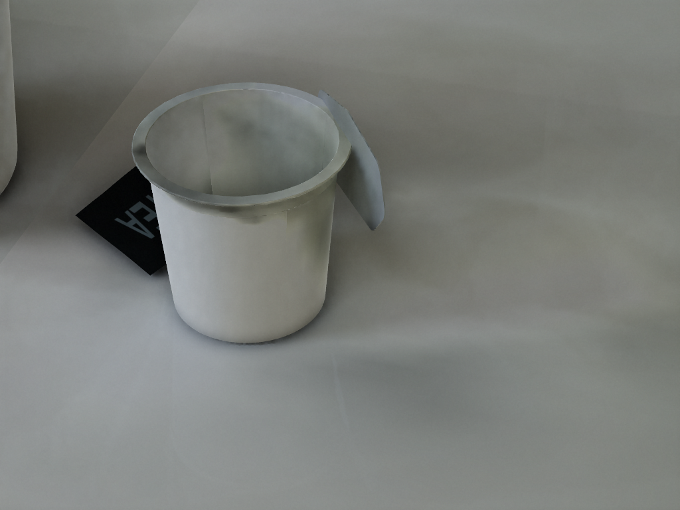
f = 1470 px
**Question:** what is distance of the small white cup at x=261, y=189 to the camera
**Answer:** around 36.7 centimeters

**Question:** Am I right that the surface at x=172, y=418 is closer to the camera than the surface at x=410, y=132, or not?
**Answer:** yep

**Question:** Estimate the distance from the camera to the surface at x=186, y=152.
**Answer:** around 35.5 centimeters

**Question:** I need to know which is nearer the camera, the surface at x=130, y=166 or the surface at x=291, y=287.
**Answer:** the surface at x=291, y=287

**Question:** Checking: how far is the surface at x=435, y=91 from my camera right now?
**Answer:** around 43.9 centimeters

**Question:** Has the surface at x=617, y=178 got more than 91 centimeters of space between it and the camera?
**Answer:** nope

